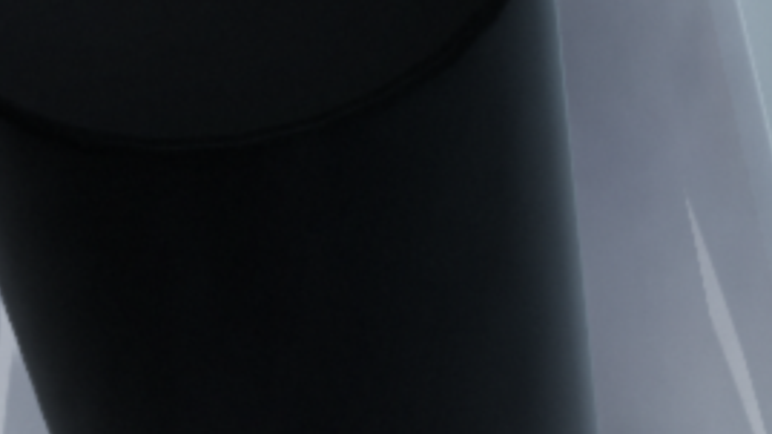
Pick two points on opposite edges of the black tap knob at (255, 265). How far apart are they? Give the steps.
Real span ≈ 3.5 cm
Edges: (5, 309), (578, 209)
Apparent span = sqrt((578 - 5)^2 + (309 - 209)^2) = 582 px
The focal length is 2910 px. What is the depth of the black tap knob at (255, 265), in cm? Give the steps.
Depth = focal length * real span / apparent span = 2910 * 3.5 / 582 = 17.5 cm
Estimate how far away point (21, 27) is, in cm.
15.9
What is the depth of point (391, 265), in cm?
16.6
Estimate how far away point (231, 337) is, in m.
0.166
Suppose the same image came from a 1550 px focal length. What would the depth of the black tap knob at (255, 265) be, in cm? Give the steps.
Depth = focal length * real span / apparent span = 1550 * 3.5 / 582 = 9.3 cm
